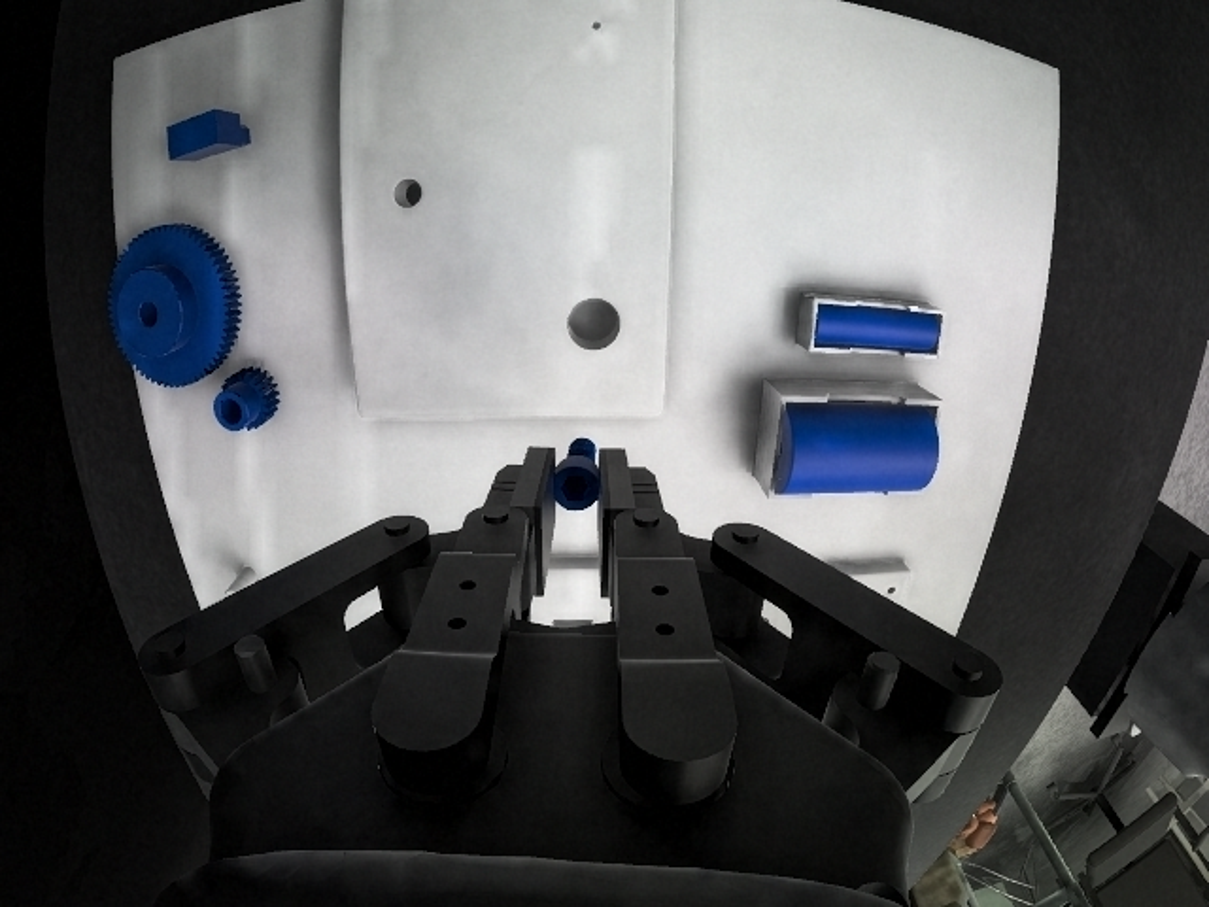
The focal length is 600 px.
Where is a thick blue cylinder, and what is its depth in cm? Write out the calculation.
Pixel: (826, 439)
Edge pixels: (856, 402), (856, 493)
Size in pixels = 493 - 402 = 91 px
Real size ≈ 3.1 cm
Distance = focal length × real size / size in pixels = 600 × 3.1 / 91 = 20.4 cm
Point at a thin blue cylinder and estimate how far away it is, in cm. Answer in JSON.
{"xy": [835, 331], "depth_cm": 19.1}
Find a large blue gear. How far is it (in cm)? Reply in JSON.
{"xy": [182, 308], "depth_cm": 17.1}
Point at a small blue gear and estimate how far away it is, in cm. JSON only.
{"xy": [254, 390], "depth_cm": 19.3}
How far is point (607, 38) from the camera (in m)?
0.153
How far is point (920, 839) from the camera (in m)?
0.371
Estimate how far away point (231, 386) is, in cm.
18.8
